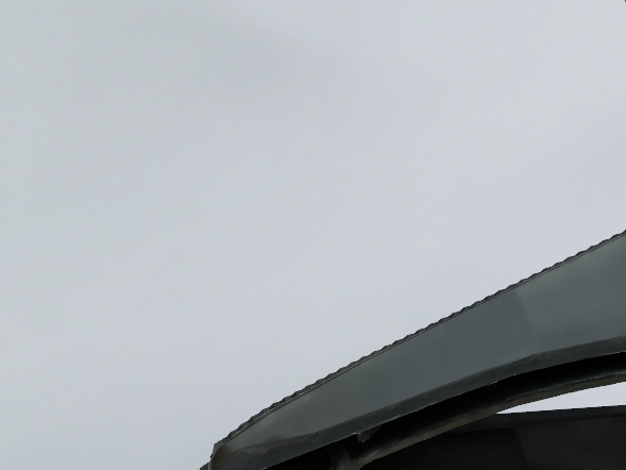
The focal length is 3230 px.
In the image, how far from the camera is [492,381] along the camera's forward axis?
1.045 feet

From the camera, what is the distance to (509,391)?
1.060 ft

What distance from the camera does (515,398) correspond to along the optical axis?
323mm

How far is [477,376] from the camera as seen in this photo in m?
0.318

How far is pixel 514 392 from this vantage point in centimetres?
32.3

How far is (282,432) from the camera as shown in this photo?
32.4 cm

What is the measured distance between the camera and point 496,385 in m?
0.324

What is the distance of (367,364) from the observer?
32.3cm

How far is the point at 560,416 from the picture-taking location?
1.136 ft

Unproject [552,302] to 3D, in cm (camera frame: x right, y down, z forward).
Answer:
(2.4, 0.7, 31.8)

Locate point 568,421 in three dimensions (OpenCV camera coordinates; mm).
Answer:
(27, 20, 348)
